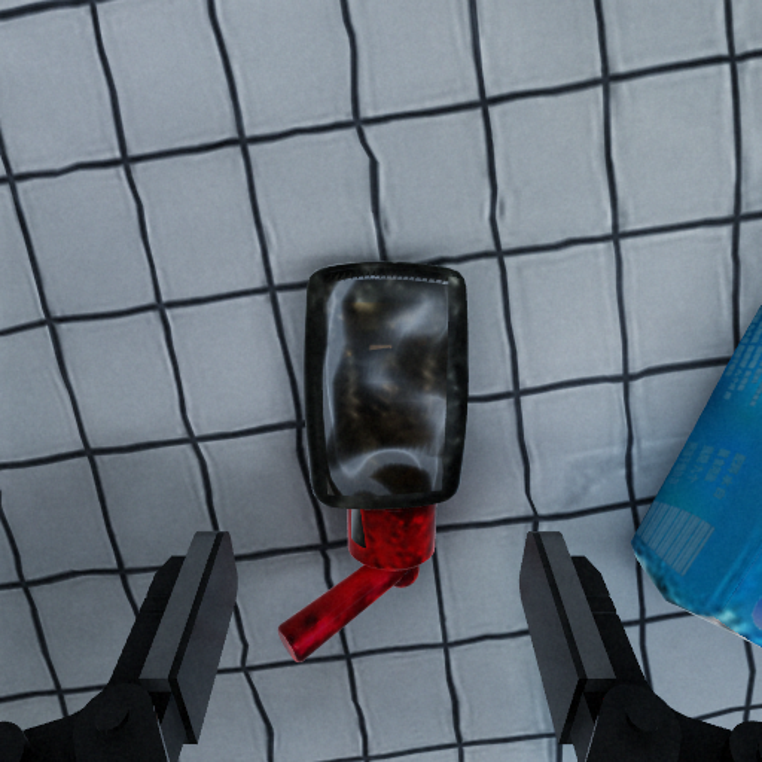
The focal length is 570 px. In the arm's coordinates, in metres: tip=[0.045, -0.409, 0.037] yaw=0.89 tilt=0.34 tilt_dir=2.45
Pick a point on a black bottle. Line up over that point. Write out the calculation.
Black bottle: pixel (374, 380)
Spot straight below the gripper: (378, 496)
Gap right in the picture ≈ -0.001 m
Gap up in the picture ≈ 0.036 m
Picture right, in the arm's axes = (cos(yaw), sin(yaw)) = (cos(0.89), sin(0.89)) = (0.629, 0.777)
Picture up, in the arm's axes = (-sin(yaw), cos(yaw)) = (-0.777, 0.629)
Move = gap right · picture right + gap up · picture up = -0.001 · (0.629, 0.777) + 0.036 · (-0.777, 0.629) = (-0.029, 0.022) m
Goal = tip + move = (0.045, -0.409) + (-0.029, 0.022) = (0.016, -0.387) m
Length of the move = √((-0.029)² + 0.022²) = 0.036 m
Lined up before the move (within 0.02 m)? 0.036 ≥ 0.02, so no
